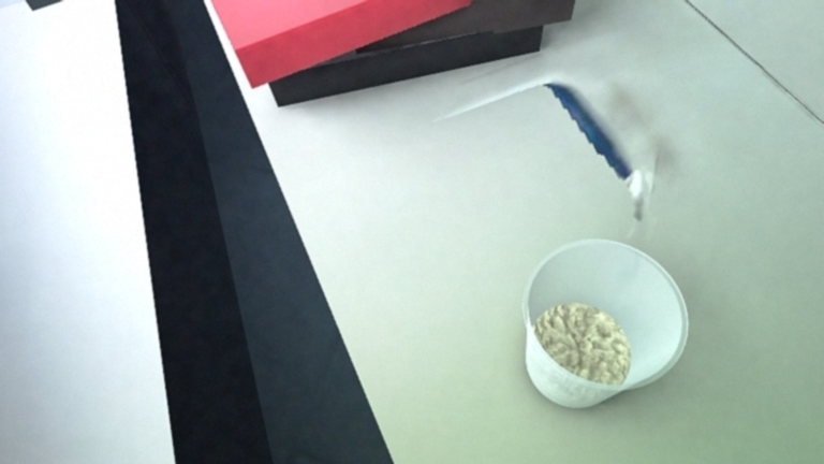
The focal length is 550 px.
Could a parallel gripper set to 0.14 m close around the clear cup?
yes
